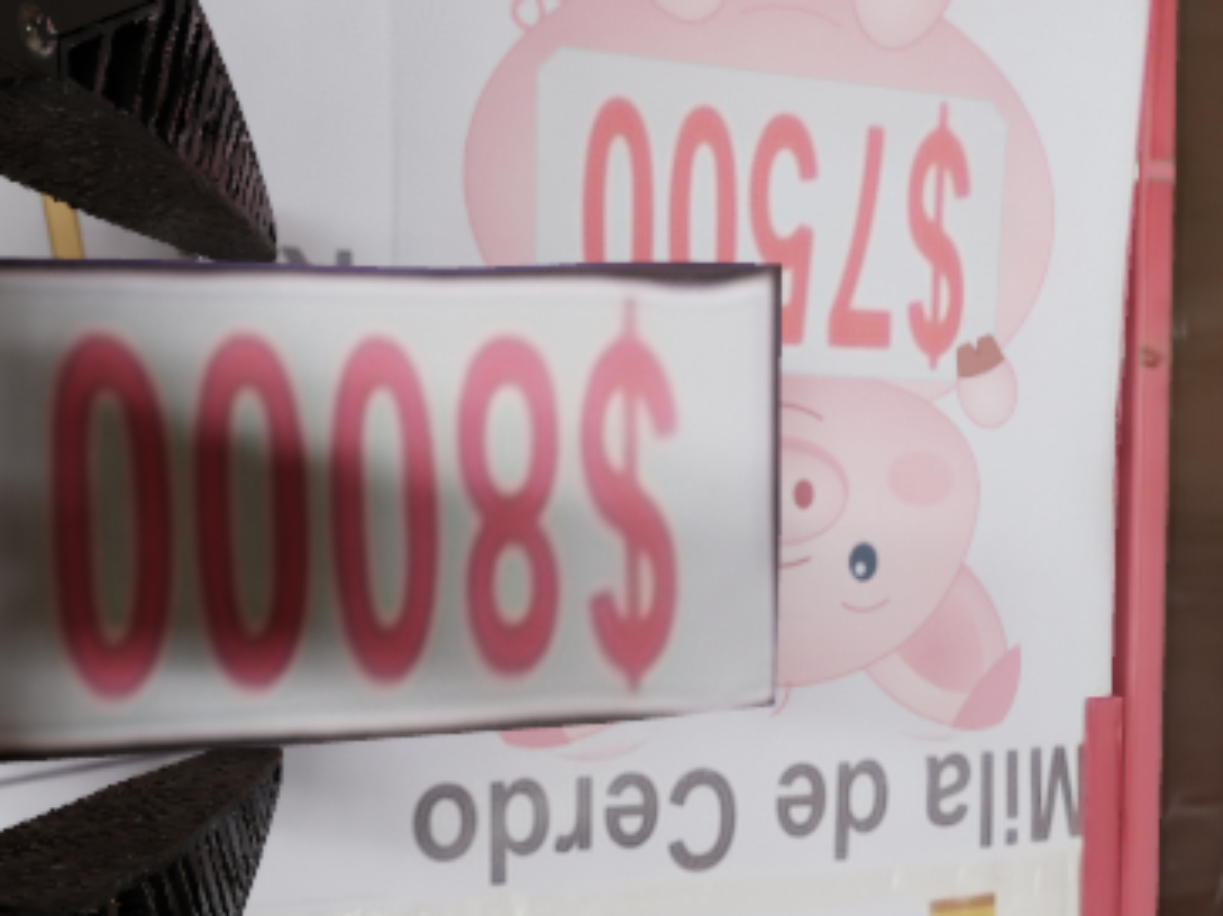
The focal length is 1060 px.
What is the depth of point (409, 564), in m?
0.194
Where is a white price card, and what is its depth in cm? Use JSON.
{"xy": [116, 429], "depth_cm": 18.3}
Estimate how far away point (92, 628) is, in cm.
18.3
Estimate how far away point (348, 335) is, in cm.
18.9
